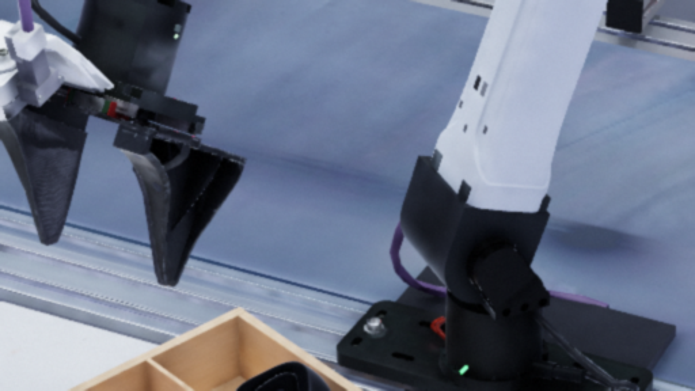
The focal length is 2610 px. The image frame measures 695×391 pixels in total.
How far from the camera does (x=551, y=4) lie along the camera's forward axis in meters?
1.542

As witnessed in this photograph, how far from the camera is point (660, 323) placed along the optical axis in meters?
1.738

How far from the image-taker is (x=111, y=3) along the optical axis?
1.414 metres

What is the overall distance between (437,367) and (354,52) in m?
0.450

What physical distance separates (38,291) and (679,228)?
453mm

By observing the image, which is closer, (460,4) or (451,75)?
(451,75)

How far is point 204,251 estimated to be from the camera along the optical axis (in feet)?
6.030

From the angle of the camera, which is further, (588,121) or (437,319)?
(588,121)

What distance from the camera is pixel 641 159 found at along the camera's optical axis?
193.1 cm

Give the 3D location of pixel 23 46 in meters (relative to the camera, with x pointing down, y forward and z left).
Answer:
(-0.075, 1.325, 0.164)

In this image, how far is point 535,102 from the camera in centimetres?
157.3

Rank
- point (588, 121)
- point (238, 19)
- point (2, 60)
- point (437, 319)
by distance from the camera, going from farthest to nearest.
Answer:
1. point (238, 19)
2. point (588, 121)
3. point (437, 319)
4. point (2, 60)

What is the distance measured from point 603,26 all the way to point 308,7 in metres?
0.242

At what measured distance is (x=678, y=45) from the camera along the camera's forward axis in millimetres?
2112

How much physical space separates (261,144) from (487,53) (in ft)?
1.359

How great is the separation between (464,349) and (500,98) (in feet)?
0.601

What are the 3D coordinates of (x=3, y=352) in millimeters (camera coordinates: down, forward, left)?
(105, 1743, 230)

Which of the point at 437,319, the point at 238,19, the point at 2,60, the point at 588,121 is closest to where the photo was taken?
the point at 2,60

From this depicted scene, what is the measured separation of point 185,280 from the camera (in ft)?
5.931

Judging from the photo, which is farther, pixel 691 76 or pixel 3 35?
pixel 691 76

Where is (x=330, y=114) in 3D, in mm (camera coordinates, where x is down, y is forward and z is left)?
(-62, 1995, 13)

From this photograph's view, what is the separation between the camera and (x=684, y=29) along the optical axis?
213.7 cm

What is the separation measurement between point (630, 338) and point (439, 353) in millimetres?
129
